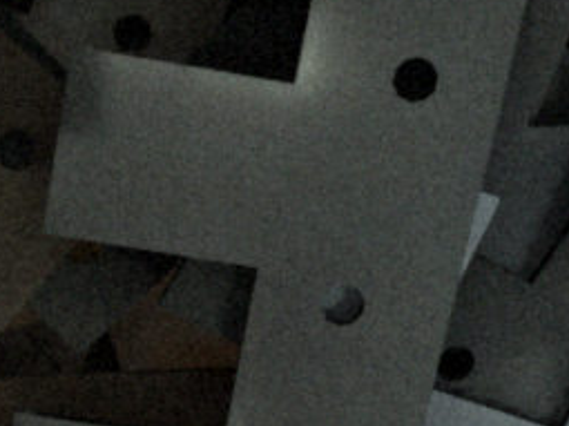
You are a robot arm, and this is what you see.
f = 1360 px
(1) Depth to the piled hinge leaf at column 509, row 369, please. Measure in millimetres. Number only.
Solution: 174
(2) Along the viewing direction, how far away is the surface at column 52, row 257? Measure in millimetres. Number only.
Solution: 166
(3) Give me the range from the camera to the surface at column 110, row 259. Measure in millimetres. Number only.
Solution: 169
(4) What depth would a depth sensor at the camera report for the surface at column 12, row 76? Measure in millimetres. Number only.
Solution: 163
